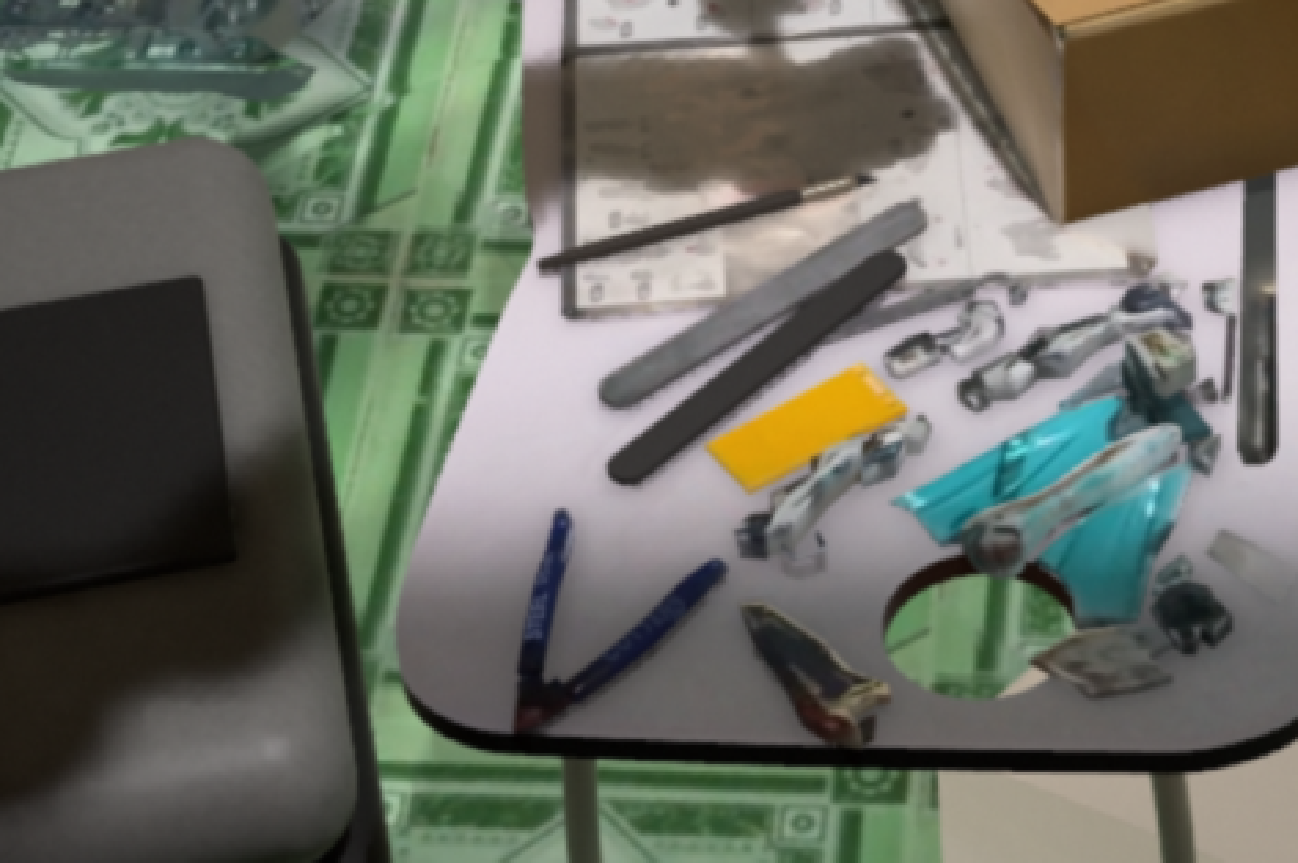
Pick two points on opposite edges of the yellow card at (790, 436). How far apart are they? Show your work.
True span ≈ 8.5 cm
Edge pixels: (726, 471), (887, 385)
Apparent span = √((887 − 726)² + (471 − 385)²) = 183 px
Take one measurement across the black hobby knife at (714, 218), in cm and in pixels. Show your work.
True span ≈ 16.3 cm
Edge pixels: (536, 265), (871, 177)
Apparent span = √((871 − 536)² + (265 − 177)²) = 346 px
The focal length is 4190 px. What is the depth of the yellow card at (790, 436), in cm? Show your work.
Depth = focal length × true span / apparent span = 4190 × 8.5 / 183 = 194.6 cm
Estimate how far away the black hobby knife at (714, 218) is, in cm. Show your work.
Depth = focal length × true span / apparent span = 4190 × 16.3 / 346 = 197.4 cm
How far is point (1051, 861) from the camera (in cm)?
197.5
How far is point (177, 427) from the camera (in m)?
2.04
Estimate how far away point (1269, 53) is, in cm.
190.5
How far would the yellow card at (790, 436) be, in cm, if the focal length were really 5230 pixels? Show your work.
Depth = focal length × true span / apparent span = 5230 × 8.5 / 183 = 242.9 cm
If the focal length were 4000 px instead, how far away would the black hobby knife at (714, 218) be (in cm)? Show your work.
Depth = focal length × true span / apparent span = 4000 × 16.3 / 346 = 188.4 cm
